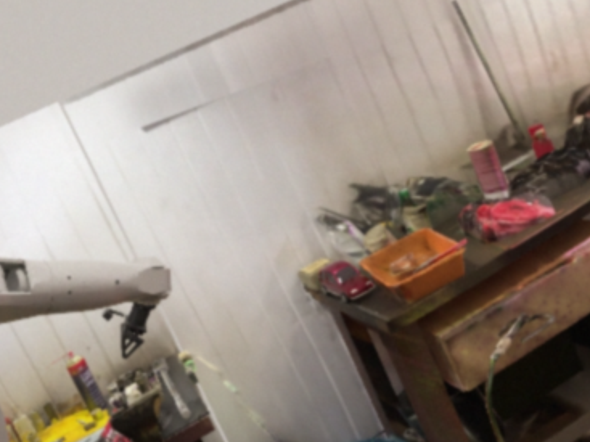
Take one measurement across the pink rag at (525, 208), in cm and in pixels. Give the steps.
Actual size ≈ 18.5 cm
Opposite edges: (492, 224), (548, 198)
Apparent size = √((548 - 492)² + (224 - 198)²) = 62 px
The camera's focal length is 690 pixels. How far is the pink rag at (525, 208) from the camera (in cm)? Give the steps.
Distance = focal length × actual size / apparent size = 690 × 18.5 / 62 = 205.9 cm
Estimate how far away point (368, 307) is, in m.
2.008
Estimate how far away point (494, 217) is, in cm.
209.2
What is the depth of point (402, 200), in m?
2.316
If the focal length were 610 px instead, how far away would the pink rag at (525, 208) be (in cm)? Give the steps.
Distance = focal length × actual size / apparent size = 610 × 18.5 / 62 = 182.0 cm
